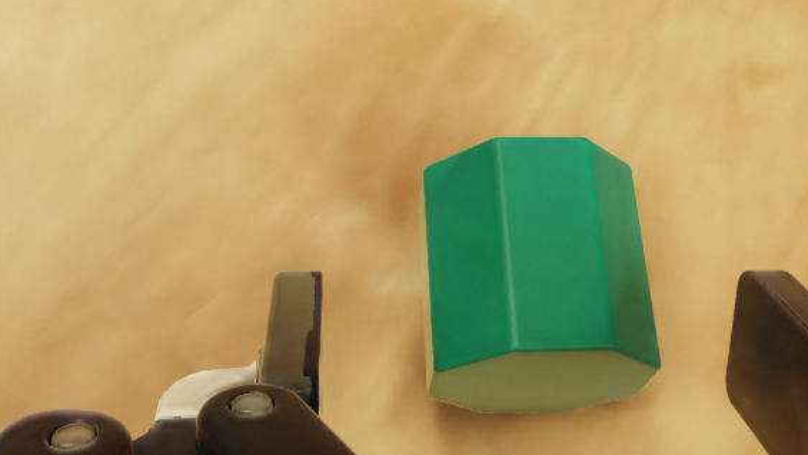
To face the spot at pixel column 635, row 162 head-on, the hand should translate 3.3 cm to the right and 0.6 cm up.
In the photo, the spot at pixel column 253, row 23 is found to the left of the gripper.
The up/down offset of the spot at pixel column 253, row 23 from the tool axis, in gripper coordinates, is 3.1 cm up.
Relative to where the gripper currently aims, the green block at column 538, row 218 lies 0.4 cm to the right and 1.2 cm up.
